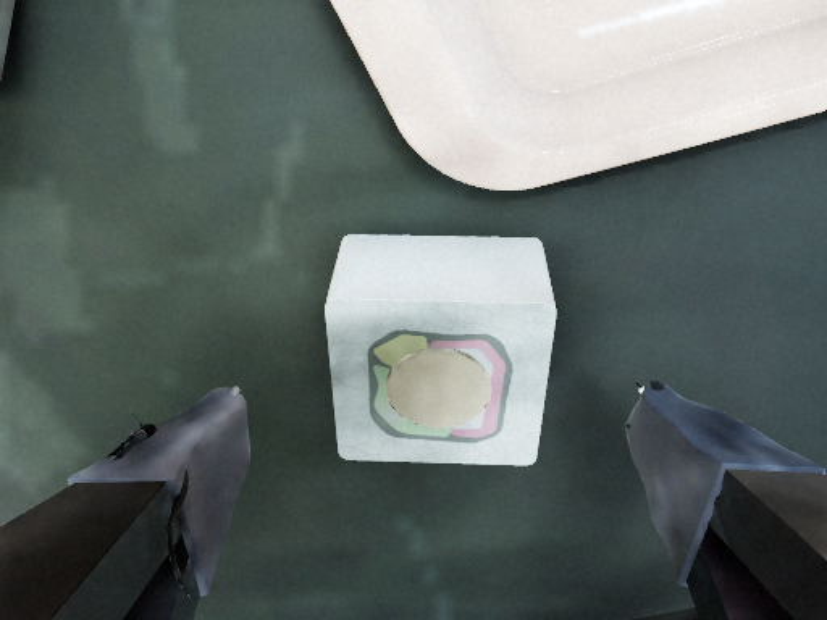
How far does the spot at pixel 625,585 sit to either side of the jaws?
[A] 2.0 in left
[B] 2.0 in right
[B] 2.0 in right
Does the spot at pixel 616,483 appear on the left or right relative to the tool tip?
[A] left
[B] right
[B] right
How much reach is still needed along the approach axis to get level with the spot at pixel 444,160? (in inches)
0.9 in
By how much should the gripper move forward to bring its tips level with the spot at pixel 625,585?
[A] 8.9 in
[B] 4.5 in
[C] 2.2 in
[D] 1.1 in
[D] 1.1 in
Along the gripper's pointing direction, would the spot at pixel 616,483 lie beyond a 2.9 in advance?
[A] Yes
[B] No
[B] No
